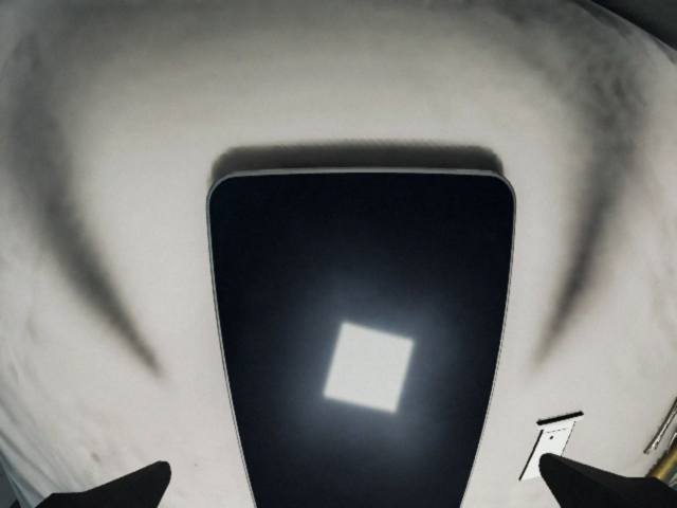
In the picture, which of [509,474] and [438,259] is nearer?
[438,259]

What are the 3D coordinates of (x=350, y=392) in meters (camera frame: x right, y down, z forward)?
(0.003, 0.037, 0.089)

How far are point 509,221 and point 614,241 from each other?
4.9cm

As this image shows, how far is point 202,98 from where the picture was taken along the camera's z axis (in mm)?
82

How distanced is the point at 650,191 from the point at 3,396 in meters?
0.291

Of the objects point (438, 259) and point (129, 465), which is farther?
point (129, 465)

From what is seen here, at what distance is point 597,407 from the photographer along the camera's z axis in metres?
0.103

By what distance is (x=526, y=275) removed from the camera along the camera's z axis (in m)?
0.092

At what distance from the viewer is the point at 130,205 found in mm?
88

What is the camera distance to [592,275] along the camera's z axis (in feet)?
0.301

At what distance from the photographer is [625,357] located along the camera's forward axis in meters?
0.098

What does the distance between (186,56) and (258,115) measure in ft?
0.095

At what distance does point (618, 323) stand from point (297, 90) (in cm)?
13.0

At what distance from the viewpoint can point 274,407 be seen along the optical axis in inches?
3.53

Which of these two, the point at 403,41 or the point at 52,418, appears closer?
the point at 403,41

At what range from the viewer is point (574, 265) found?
0.091 m

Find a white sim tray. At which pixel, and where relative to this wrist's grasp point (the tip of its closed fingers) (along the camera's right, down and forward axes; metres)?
[557,436], offset (0.080, 0.012, 0.015)

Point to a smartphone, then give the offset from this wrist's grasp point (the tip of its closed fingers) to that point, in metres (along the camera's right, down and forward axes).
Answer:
(369, 388), offset (0.003, -0.022, 0.000)

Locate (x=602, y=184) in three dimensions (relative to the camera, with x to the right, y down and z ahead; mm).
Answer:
(83, -22, 86)
